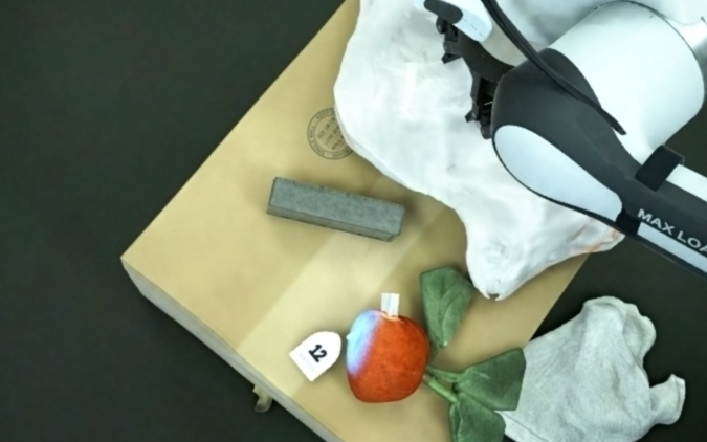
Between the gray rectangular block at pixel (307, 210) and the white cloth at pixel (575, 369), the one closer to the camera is the gray rectangular block.
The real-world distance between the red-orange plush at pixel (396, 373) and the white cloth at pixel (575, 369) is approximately 40.8 cm.
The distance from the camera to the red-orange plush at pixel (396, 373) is 76.7 cm.
